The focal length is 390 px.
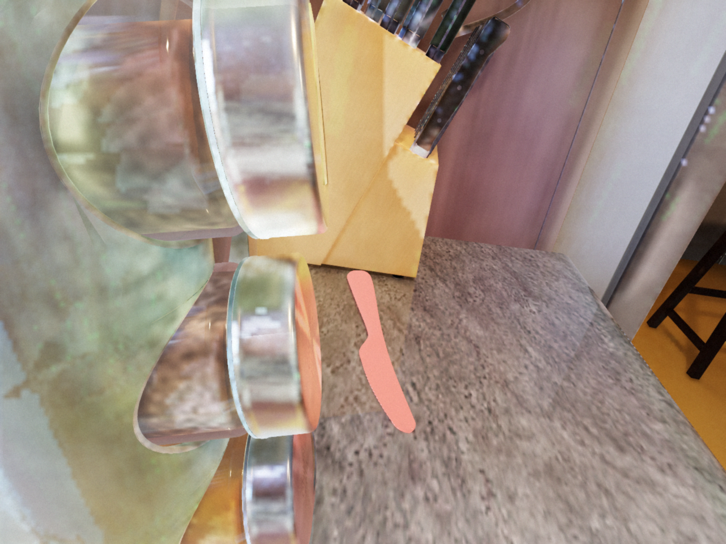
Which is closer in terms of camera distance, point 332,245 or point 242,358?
point 242,358

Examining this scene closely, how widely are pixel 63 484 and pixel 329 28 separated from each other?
0.29 metres

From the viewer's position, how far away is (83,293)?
6.1 centimetres

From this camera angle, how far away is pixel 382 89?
0.29 metres

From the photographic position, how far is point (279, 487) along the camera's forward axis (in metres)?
0.11

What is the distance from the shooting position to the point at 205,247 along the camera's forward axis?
0.08 metres

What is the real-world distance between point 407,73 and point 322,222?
0.843ft

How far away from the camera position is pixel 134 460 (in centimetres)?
8.3

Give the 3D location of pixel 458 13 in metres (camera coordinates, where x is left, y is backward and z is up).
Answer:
(-0.066, -0.271, 0.178)

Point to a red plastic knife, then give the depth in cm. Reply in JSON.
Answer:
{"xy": [379, 362], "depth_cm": 27.2}

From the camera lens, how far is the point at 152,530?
0.316 feet

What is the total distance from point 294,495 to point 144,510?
0.04 meters

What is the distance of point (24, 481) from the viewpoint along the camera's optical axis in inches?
2.81

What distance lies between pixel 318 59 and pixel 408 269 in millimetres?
188

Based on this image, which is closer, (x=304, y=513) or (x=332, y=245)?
(x=304, y=513)

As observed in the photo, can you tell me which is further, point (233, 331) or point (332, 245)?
point (332, 245)

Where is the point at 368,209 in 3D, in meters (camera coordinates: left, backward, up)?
(-0.005, -0.342, 0.054)

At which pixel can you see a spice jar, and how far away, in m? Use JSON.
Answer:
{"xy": [269, 357], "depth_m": 0.078}

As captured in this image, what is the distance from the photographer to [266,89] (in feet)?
0.17
